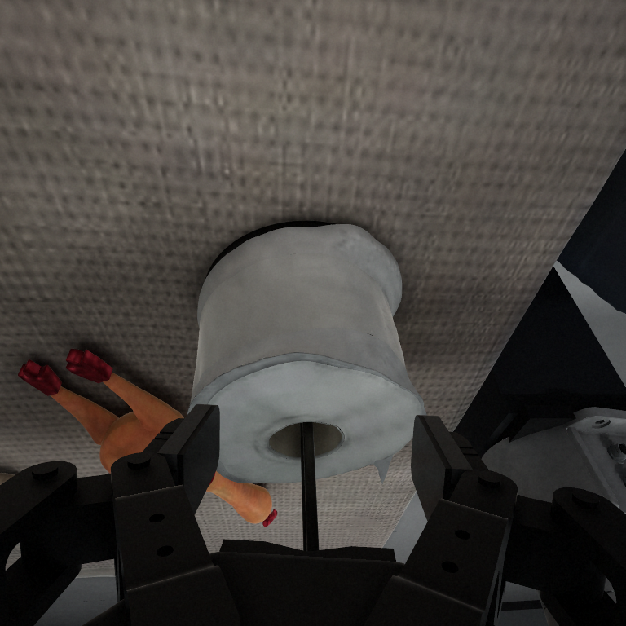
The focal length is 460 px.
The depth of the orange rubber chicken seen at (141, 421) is 37.5 centimetres.
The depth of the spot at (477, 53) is 20.3 centimetres.
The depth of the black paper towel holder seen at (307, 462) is 21.8 centimetres.
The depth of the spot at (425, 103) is 21.8 centimetres.
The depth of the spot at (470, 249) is 28.7 centimetres.
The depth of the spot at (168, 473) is 10.2 centimetres.
